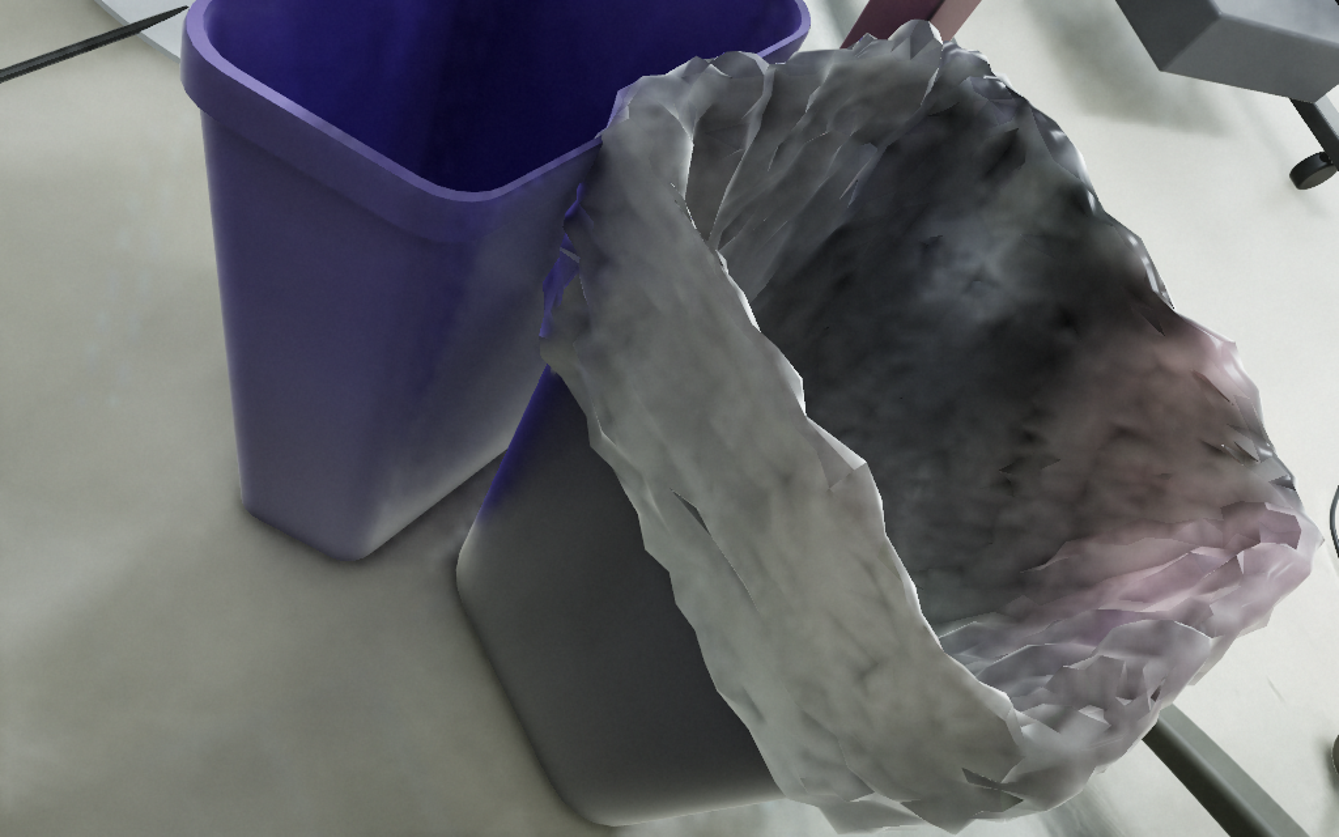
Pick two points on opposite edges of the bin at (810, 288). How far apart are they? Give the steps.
Physical size ≈ 43.6 cm
Edge pixels: (515, 713), (1119, 222)
Size in pixels = √((1119 - 515)² + (713 - 222)²) = 778 px
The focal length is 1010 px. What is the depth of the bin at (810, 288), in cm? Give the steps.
Depth = focal length · physical size / size in pixels = 1010 · 43.6 / 778 = 56.6 cm
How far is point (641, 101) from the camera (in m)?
0.380
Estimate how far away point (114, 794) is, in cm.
53.7
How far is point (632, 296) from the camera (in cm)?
39.0
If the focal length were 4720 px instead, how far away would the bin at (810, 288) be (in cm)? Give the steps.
Depth = focal length · physical size / size in pixels = 4720 · 43.6 / 778 = 264.5 cm
